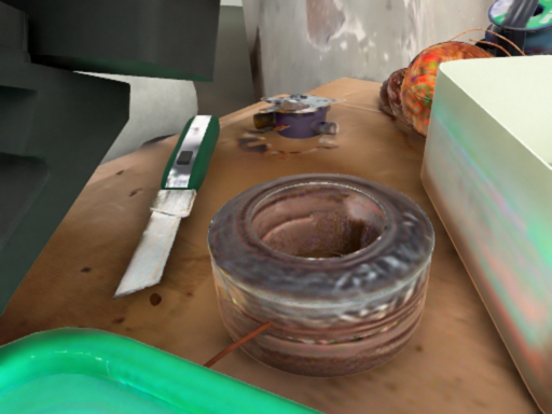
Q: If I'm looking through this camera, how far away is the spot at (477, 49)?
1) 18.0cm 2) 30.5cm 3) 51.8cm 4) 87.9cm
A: 2)
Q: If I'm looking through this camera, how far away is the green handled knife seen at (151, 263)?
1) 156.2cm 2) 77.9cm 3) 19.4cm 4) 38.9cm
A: 3)
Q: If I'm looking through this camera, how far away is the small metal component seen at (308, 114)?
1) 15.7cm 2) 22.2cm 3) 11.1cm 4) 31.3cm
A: 4)
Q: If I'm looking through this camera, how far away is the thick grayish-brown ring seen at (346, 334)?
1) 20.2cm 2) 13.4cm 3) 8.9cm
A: 2)
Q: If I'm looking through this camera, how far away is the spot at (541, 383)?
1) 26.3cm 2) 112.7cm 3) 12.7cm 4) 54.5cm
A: 3)
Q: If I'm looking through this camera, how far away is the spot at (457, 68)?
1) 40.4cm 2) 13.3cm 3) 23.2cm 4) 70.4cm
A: 3)
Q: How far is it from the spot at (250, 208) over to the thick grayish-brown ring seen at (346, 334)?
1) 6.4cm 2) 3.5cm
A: 1)
